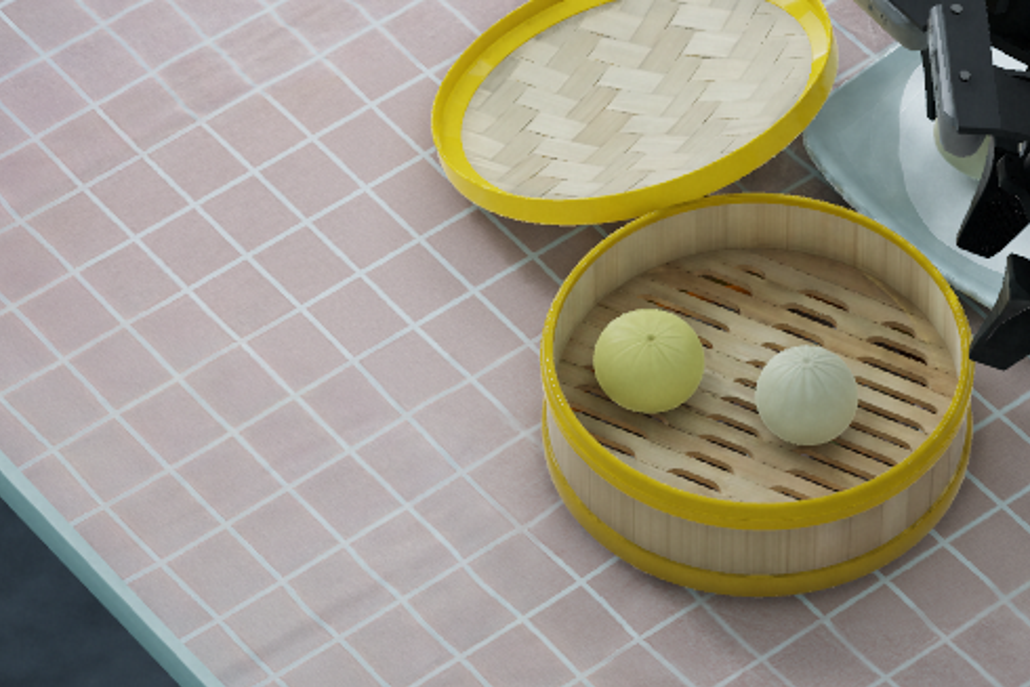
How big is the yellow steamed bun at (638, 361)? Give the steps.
Physical span ≈ 5.7 cm
Edges: (592, 361), (704, 361)
Span in pixels = 704 − 592 = 112 px
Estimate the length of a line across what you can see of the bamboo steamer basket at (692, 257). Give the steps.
Physical span ≈ 21.5 cm
Edges: (544, 394), (970, 394)
Span in pixels = 970 − 544 = 426 px
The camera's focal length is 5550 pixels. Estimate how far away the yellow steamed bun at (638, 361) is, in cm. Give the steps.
Depth = focal length × physical span / span in pixels = 5550 × 5.7 / 112 = 282.5 cm
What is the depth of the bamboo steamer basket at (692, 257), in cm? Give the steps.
Depth = focal length × physical span / span in pixels = 5550 × 21.5 / 426 = 280.1 cm
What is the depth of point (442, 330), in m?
2.92
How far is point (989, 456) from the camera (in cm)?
286.2
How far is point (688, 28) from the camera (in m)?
3.03
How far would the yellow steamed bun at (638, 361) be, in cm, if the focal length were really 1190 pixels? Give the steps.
Depth = focal length × physical span / span in pixels = 1190 × 5.7 / 112 = 60.6 cm
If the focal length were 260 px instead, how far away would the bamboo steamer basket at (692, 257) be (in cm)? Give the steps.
Depth = focal length × physical span / span in pixels = 260 × 21.5 / 426 = 13.1 cm
